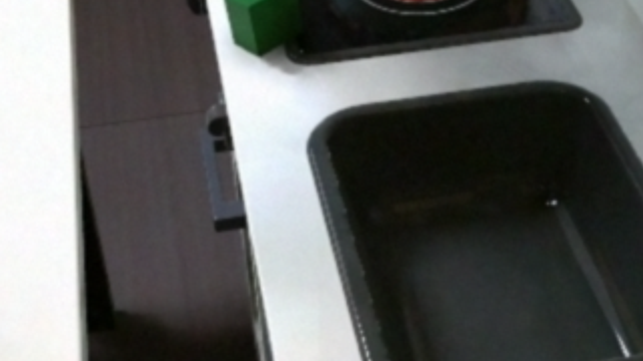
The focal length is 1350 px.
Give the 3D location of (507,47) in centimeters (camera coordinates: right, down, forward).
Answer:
(11.8, -8.4, 85.5)

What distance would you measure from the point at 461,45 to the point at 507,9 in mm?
50

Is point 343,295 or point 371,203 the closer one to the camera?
point 343,295

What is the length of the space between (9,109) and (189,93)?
31.02 inches

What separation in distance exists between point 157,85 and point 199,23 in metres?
0.16

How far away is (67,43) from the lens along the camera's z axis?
1110mm

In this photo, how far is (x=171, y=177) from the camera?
1.68m

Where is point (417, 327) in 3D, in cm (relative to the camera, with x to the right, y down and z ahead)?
(5.3, 8.1, 74.5)

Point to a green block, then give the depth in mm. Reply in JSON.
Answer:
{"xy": [275, 17], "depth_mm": 853}

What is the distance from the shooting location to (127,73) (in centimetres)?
186.9

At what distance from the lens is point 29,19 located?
1.14 metres

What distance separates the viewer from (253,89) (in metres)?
0.83

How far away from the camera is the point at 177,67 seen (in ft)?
6.15

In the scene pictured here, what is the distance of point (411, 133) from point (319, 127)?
5.8 cm

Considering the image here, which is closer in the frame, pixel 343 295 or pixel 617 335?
pixel 343 295

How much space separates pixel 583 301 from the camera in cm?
75.4

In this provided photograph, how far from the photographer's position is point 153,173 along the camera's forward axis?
168.8cm
